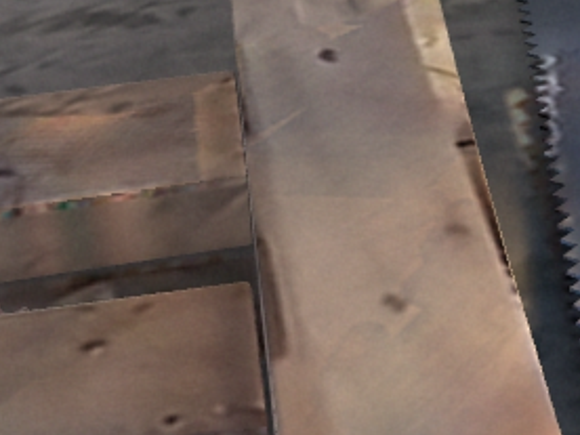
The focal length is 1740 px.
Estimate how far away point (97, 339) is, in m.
0.326
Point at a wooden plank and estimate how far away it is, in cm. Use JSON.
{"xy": [429, 410], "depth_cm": 30.4}
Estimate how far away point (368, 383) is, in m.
0.309
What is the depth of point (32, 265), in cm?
36.6
